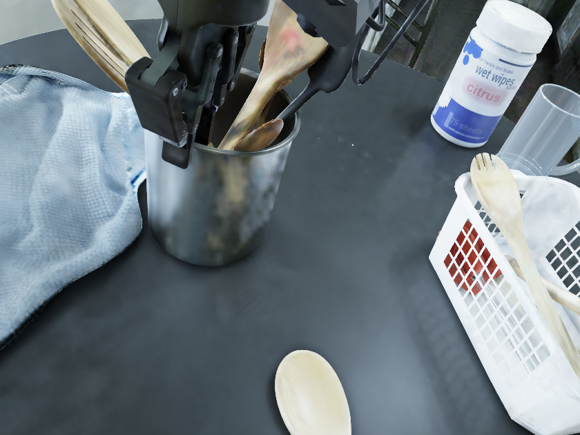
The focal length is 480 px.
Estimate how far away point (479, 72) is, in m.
0.730
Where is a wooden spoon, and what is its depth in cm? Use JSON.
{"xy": [309, 380], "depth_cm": 44.0}
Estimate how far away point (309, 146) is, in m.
0.698
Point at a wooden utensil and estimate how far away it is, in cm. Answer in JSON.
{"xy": [498, 206], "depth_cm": 54.8}
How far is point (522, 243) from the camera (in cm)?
53.6
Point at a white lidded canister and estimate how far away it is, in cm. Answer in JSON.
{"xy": [474, 94], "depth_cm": 75.1}
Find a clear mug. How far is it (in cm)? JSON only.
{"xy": [533, 150], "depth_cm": 71.7}
